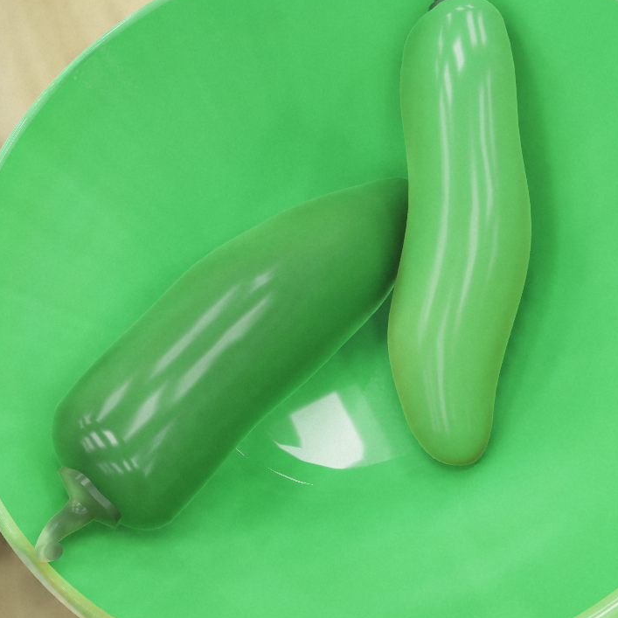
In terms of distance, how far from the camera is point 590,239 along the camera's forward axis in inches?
5.36

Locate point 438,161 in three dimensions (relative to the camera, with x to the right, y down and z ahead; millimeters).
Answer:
(29, -33, 130)

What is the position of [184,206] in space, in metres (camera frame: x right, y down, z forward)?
(-0.038, -0.031, 0.171)

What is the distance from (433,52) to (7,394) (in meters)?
0.120

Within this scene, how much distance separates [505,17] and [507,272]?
2.31 inches

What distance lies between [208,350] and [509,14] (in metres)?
0.103

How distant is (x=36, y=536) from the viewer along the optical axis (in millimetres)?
97

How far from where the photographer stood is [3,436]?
0.111m

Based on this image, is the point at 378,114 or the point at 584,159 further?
the point at 378,114

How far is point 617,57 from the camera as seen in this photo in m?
0.122

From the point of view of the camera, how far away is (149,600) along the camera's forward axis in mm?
95

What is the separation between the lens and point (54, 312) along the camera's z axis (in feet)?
0.455

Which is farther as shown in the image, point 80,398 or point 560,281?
point 560,281

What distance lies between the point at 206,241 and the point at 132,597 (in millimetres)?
111

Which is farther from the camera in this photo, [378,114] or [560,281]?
[378,114]

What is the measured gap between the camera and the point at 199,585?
4.09 inches

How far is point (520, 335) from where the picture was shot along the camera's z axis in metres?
0.155
